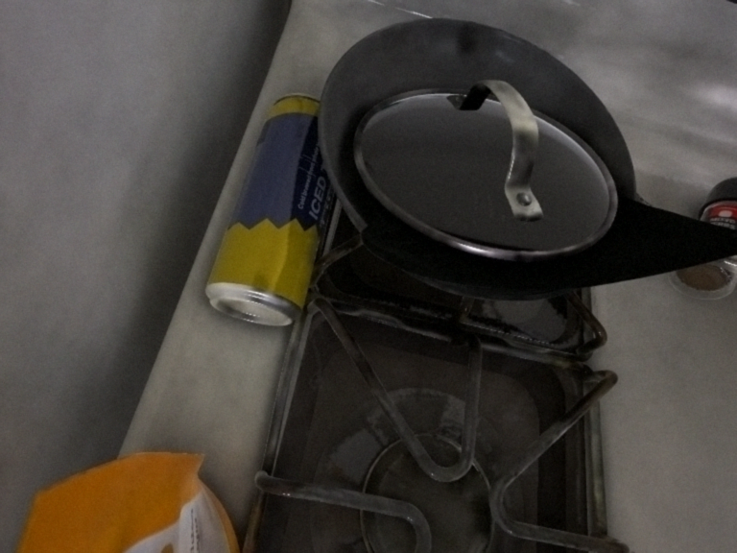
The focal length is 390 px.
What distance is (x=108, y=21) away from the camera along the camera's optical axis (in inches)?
6.62

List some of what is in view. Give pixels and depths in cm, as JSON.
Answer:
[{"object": "grate", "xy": [310, 491], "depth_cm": 19.4}, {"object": "pan lid", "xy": [498, 176], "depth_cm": 22.3}]

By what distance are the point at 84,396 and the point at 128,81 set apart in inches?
6.72

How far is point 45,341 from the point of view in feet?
0.577

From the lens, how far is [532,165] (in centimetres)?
21.2

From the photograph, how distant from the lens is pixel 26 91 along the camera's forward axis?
136mm

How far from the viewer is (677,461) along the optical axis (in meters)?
0.277

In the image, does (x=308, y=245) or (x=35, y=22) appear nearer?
(x=35, y=22)

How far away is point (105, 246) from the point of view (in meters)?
0.205

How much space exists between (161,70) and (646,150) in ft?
1.397

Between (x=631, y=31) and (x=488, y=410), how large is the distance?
351mm

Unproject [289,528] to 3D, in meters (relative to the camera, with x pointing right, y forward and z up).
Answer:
(-0.049, 0.239, -0.155)

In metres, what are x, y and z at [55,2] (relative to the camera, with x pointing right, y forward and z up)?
(-0.112, 0.139, 0.098)

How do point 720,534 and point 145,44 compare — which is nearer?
point 145,44

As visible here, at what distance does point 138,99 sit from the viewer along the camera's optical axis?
20.4 centimetres

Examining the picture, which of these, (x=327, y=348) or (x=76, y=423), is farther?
(x=327, y=348)

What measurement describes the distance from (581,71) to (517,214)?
0.893ft

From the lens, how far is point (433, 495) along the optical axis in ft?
0.773
